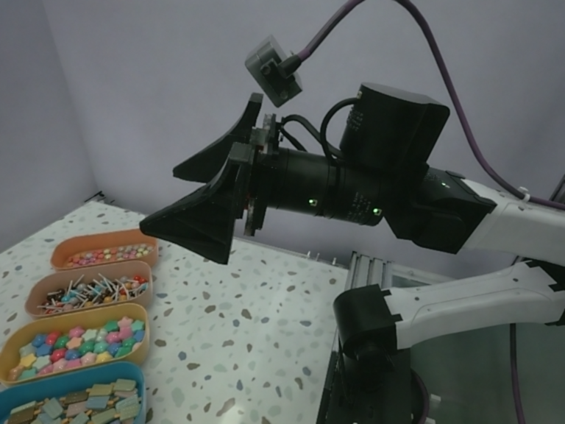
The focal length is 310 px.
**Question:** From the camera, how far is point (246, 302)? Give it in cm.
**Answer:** 59 centimetres

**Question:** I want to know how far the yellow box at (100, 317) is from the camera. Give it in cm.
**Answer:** 51 centimetres

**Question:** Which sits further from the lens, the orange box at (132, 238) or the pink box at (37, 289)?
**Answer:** the orange box

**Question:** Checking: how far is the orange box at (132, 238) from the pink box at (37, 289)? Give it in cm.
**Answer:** 19 centimetres

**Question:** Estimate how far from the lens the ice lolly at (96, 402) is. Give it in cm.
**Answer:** 41 centimetres

